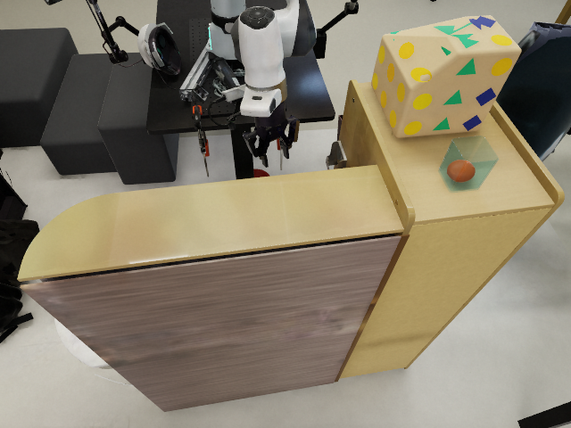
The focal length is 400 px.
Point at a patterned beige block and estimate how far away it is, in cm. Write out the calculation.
Location: (417, 63)
Edge pixels: (371, 82), (511, 70)
Apparent size = sqrt((511 - 371)**2 + (82 - 70)**2) = 141 px
True size ~ 26.4 cm
Distance = focal length * true size / apparent size = 400 * 26.4 / 141 = 74.9 cm
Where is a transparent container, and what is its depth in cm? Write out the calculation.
Location: (475, 173)
Edge pixels: (448, 190), (484, 136)
Apparent size = sqrt((484 - 448)**2 + (190 - 136)**2) = 65 px
True size ~ 10.8 cm
Distance = focal length * true size / apparent size = 400 * 10.8 / 65 = 66.5 cm
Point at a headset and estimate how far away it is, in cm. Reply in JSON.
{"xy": [161, 51], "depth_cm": 132.7}
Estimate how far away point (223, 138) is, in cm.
222.5
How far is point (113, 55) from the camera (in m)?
1.193
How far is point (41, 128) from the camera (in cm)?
205.3
